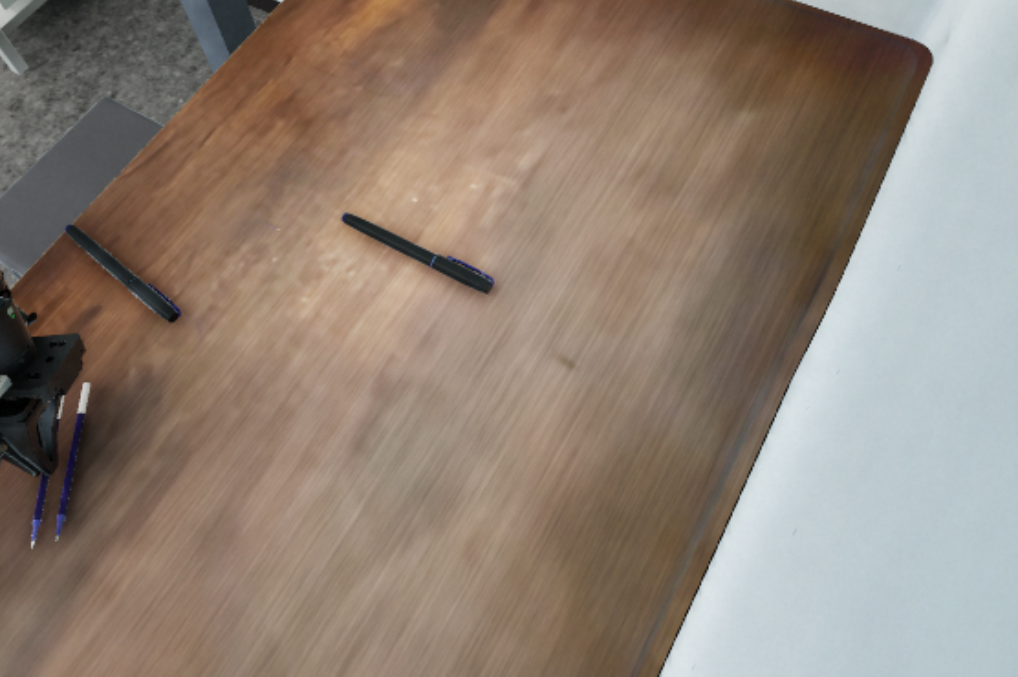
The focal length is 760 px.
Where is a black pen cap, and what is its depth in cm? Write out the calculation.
Position in the image: (458, 275)
Edge pixels: (434, 258), (492, 287)
Apparent span = sqrt((492 - 434)**2 + (287 - 258)**2) = 65 px
Physical span ~ 5.5 cm
Depth = focal length * physical span / apparent span = 760 * 5.5 / 65 = 64.3 cm
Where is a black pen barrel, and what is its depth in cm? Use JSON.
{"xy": [423, 257], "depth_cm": 64.0}
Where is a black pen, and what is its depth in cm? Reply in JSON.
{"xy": [85, 242], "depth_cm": 67.2}
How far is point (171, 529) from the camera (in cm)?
56.3
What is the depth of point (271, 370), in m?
0.616
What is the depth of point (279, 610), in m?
0.532
